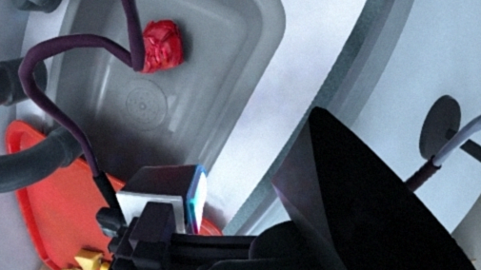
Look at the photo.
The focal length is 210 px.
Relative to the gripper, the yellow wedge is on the left.
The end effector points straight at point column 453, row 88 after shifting 23.5 centimeters right and 4.9 centimeters up.
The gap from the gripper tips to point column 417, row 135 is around 18.9 centimeters.
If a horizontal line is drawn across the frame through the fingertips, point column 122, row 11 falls above it.
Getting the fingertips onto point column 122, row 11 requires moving 12.8 centimeters left, 11.0 centimeters up and 12.5 centimeters forward.
